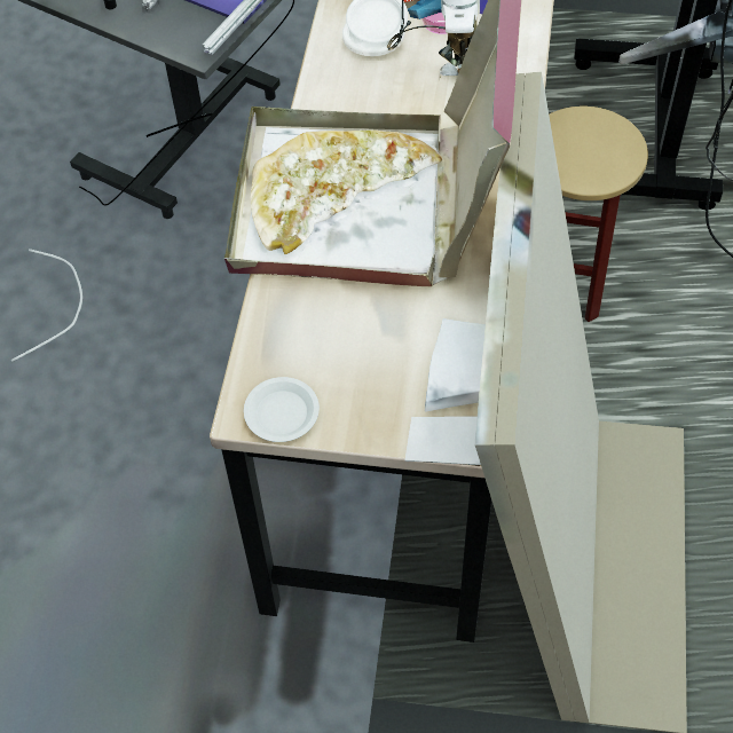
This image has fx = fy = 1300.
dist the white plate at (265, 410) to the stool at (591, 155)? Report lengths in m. 1.31 m
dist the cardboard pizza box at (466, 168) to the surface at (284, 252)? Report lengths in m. 0.44 m
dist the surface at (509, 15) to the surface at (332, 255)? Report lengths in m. 0.64 m
